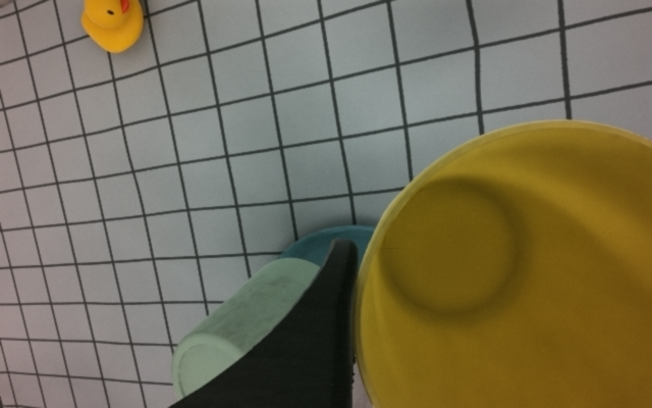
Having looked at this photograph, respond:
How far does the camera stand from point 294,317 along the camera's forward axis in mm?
73

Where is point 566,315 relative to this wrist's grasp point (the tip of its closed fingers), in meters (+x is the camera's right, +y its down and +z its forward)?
(0.026, 0.016, 0.024)

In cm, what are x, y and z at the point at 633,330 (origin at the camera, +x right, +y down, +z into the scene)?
(7.5, 3.1, 11.2)

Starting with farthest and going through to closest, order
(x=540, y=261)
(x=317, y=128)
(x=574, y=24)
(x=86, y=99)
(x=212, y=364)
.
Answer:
(x=86, y=99) > (x=317, y=128) > (x=574, y=24) > (x=212, y=364) > (x=540, y=261)

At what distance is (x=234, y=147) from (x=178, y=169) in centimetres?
5.7

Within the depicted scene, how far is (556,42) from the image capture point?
0.26m

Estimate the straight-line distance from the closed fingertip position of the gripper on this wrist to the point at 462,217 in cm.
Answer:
5.4

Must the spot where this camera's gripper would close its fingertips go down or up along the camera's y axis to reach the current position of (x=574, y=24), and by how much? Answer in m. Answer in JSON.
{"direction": "up", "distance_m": 0.116}

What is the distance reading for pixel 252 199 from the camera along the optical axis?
0.35 metres

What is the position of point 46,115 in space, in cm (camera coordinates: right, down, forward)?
(-25.3, -8.0, 41.3)

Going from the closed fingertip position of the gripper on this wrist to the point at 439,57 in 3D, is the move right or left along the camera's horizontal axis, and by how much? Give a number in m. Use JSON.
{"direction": "right", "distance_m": 0.025}

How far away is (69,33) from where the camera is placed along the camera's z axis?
0.39 m

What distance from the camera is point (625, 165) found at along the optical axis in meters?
0.09

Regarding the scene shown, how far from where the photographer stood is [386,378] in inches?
3.99

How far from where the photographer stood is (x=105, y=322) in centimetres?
43.3

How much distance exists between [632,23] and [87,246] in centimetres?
44.6

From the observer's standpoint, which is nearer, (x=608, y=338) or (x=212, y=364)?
(x=608, y=338)

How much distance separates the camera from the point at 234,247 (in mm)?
363

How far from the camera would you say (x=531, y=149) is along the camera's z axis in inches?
4.09

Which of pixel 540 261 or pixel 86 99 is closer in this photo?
pixel 540 261

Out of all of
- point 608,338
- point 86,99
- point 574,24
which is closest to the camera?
point 608,338

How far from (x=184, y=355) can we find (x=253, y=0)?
0.24 metres

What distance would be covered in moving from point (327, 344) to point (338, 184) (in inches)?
10.17

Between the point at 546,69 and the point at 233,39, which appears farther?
the point at 233,39

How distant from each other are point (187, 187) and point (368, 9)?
194mm

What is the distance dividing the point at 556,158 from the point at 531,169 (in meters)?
0.02

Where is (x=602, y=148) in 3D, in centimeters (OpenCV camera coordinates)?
(5.5, -1.1, 9.1)
